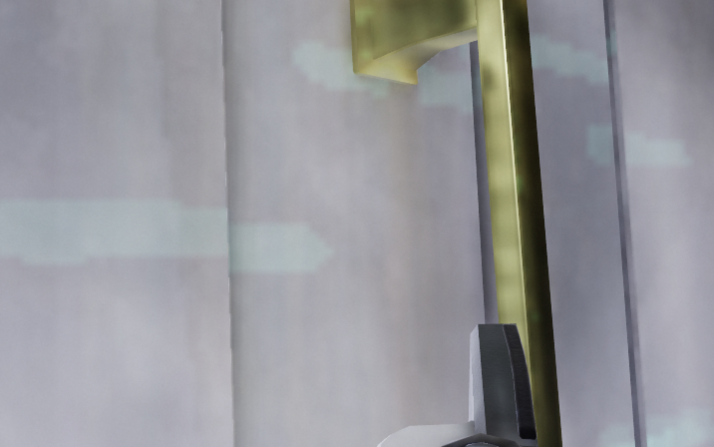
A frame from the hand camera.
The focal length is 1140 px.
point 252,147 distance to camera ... 214 mm
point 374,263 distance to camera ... 236 mm
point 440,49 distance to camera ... 238 mm
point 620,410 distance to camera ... 294 mm
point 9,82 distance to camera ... 169 mm
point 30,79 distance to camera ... 172 mm
